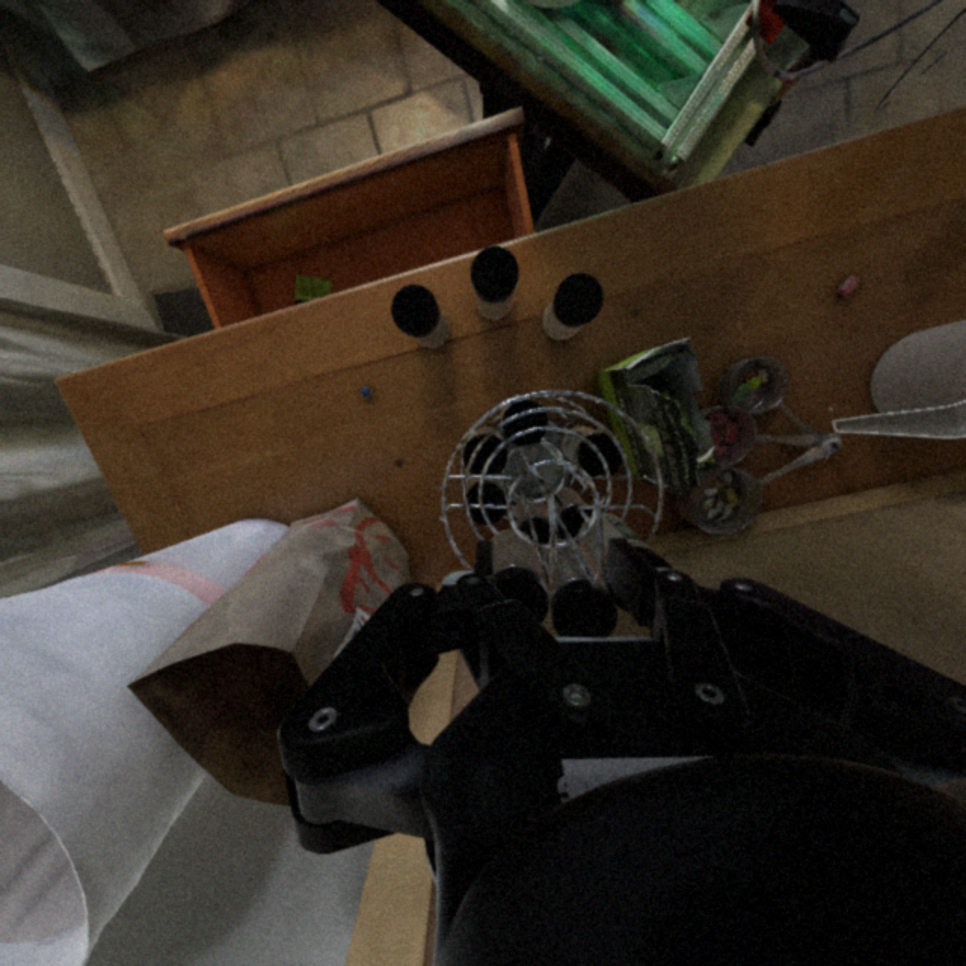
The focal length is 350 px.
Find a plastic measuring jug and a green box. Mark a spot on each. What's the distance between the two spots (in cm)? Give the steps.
Plastic measuring jug: pixel (921, 370), depth ≈ 35.8 cm
Green box: pixel (616, 382), depth ≈ 36.9 cm
Difference in the image plane ≈ 30.6 cm
Depth difference = 36.9 - 35.8 = 1.1 cm
Total distance = √(difference in the image plane² + depth difference²) = √(30.6² + 1.1²) = 30.6 cm
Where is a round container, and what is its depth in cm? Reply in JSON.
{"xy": [720, 522], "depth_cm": 45.2}
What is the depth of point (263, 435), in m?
0.45
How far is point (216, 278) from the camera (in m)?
0.56
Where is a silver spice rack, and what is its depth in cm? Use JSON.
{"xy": [530, 477], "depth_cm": 44.7}
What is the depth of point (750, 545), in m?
0.40
